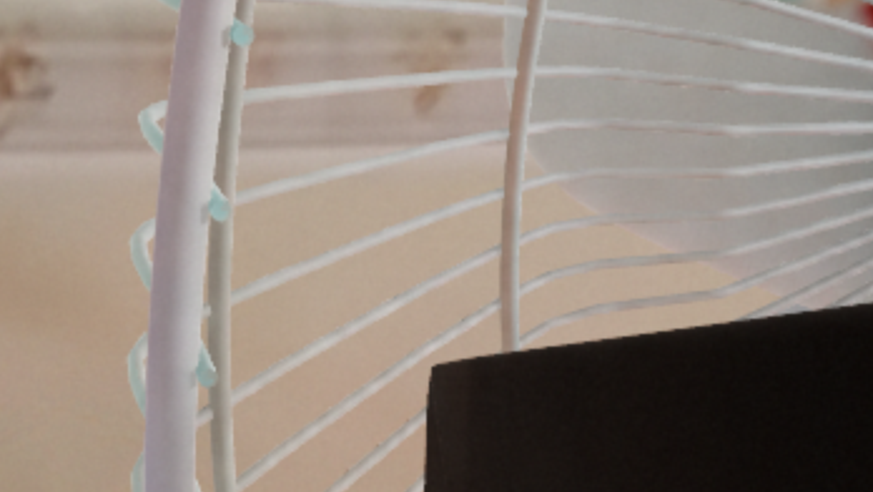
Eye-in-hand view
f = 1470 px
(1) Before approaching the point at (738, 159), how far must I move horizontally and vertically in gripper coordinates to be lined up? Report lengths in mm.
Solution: Right by 94mm, then down by 15mm
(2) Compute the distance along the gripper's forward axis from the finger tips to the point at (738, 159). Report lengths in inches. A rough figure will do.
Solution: Around 7in
